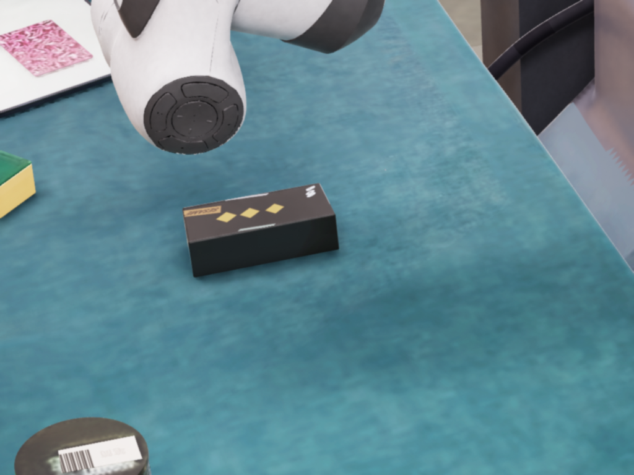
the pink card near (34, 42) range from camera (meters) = 2.21
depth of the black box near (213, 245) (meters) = 1.88
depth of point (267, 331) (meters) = 1.83
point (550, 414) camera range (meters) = 1.73
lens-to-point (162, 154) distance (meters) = 2.05
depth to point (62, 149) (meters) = 2.07
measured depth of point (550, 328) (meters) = 1.81
